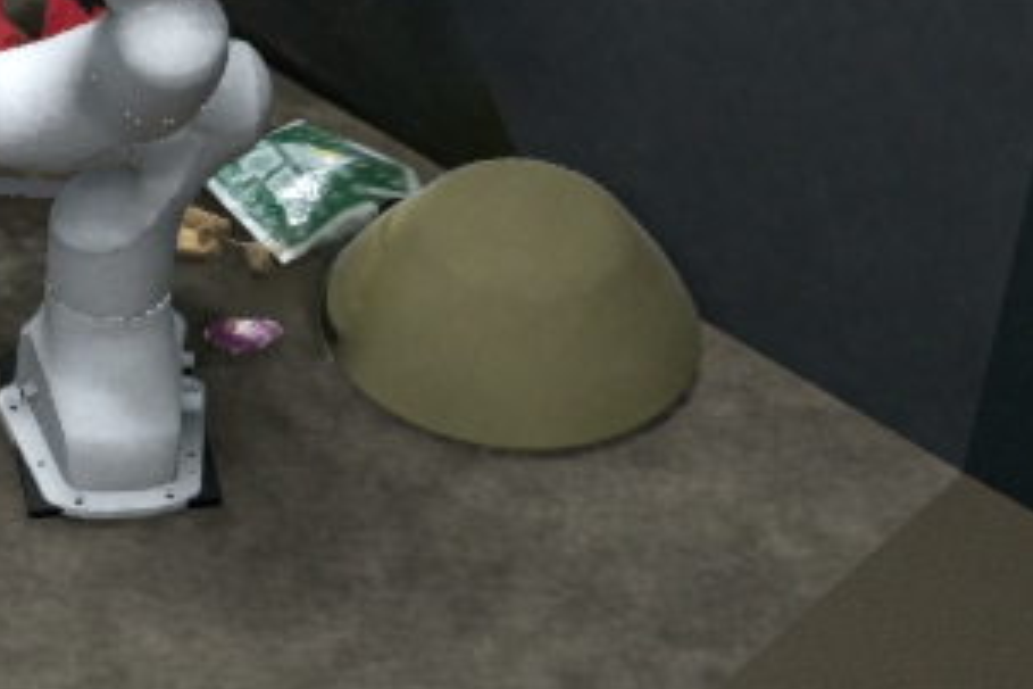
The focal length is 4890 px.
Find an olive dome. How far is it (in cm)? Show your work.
Position in the image: (594, 305)
Edges: (404, 201), (615, 436)
Apparent size = √((615 - 404)² + (436 - 201)²) = 316 px
Real size ≈ 28.7 cm
Distance from the camera = focal length × real size / apparent size = 4890 × 28.7 / 316 = 444.1 cm
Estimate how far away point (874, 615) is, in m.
4.209
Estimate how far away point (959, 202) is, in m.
4.194
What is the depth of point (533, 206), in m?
4.353
